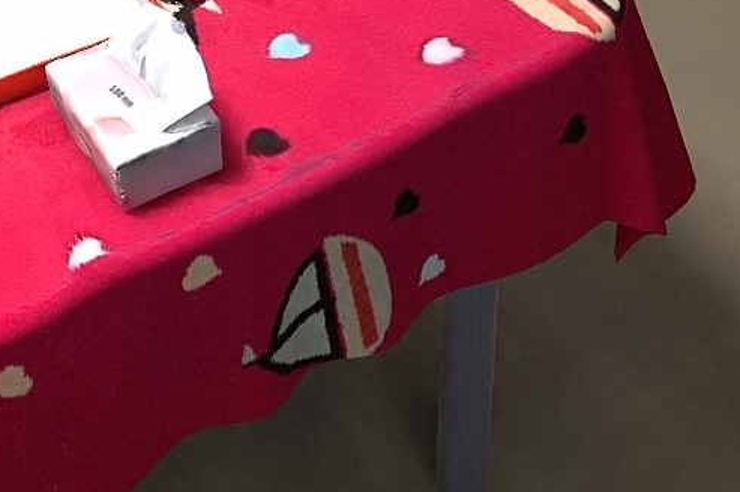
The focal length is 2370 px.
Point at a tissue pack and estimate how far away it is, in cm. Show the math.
Location: (126, 75)
Edges: (106, 40), (186, 184)
Size in pixels = √((186 − 106)² + (184 − 40)²) = 165 px
True size ≈ 12.4 cm
Distance from the camera = focal length × true size ÷ size in pixels = 2370 × 12.4 ÷ 165 = 178.1 cm
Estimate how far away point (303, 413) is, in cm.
243.5
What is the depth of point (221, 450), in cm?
240.4
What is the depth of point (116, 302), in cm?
169.7
